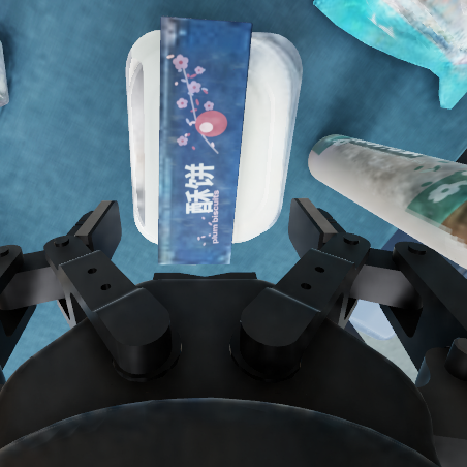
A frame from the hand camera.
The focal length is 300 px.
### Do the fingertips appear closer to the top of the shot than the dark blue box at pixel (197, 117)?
no

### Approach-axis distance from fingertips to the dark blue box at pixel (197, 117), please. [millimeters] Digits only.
68

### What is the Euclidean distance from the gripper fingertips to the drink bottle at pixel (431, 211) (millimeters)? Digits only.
126

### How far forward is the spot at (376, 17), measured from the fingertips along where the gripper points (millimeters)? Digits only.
173

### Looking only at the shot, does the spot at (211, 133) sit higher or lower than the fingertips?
higher

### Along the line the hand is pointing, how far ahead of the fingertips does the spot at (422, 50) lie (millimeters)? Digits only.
171

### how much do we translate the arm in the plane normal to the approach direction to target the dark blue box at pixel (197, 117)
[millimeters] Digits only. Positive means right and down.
-4, -39

